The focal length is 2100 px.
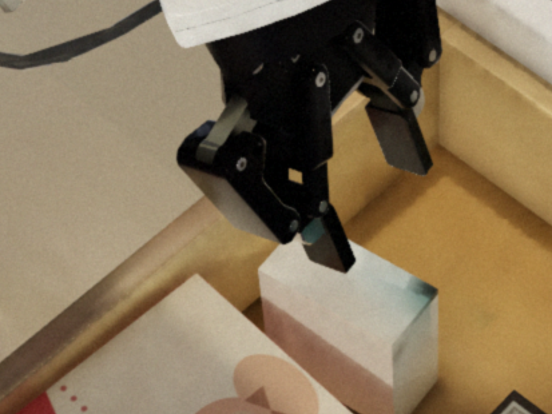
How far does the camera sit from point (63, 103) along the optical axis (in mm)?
2042

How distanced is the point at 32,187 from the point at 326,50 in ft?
3.90

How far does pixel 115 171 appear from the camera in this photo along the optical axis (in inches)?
78.37

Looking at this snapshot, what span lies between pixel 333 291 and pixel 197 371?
0.07 metres

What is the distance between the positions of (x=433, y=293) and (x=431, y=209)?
0.418ft

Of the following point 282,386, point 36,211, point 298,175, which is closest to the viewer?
point 282,386

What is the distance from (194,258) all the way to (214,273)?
2.5 centimetres

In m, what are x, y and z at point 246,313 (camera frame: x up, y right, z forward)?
(-0.052, -0.014, 1.027)

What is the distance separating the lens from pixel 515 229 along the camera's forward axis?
104.8cm

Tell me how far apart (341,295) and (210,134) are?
0.16m

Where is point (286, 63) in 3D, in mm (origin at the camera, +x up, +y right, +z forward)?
(55, 4, 806)

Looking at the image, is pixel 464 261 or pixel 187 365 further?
pixel 464 261

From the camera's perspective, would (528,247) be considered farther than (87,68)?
No

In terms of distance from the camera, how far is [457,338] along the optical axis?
1012 millimetres

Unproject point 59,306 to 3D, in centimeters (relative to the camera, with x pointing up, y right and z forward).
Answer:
(-9.1, -19.7, 190.7)

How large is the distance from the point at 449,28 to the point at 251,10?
32.7cm

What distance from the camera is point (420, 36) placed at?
0.87m

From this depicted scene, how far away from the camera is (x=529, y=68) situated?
39.38 inches

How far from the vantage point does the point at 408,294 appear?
36.89 inches

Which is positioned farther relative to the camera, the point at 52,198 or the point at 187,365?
the point at 52,198

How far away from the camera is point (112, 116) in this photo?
202.9 cm

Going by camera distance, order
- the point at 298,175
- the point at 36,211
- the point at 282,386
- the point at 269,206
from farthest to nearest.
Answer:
the point at 36,211 > the point at 298,175 > the point at 282,386 > the point at 269,206

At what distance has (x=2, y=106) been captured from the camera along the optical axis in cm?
204.5
